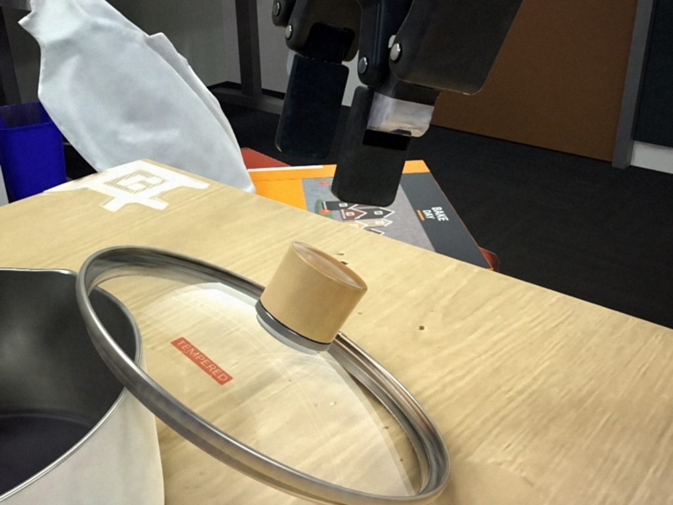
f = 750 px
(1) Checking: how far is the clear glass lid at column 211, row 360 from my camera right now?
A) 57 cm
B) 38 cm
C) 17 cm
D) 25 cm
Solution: D
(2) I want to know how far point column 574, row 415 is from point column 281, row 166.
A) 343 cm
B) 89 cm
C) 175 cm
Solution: B
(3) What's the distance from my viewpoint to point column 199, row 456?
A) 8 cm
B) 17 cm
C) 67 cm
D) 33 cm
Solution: D
